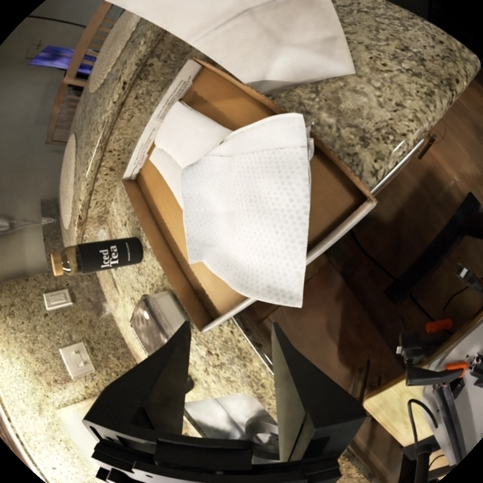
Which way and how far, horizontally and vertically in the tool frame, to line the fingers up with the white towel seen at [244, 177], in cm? 1 cm to the right, then 11 cm up.
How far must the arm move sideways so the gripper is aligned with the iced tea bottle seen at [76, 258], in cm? 34 cm to the left.
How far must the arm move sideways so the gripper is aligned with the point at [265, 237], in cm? 3 cm to the right.
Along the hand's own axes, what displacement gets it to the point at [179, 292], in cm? 11 cm to the left, then 7 cm down, then 23 cm forward.
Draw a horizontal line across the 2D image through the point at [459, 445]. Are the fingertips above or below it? Above.
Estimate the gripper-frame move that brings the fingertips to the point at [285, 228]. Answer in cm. 5 cm to the right, then 6 cm up, then 7 cm forward.
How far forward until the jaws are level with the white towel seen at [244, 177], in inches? 4 in.
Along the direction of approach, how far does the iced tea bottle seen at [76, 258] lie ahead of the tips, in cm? 23 cm.
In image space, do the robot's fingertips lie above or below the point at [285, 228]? Below.
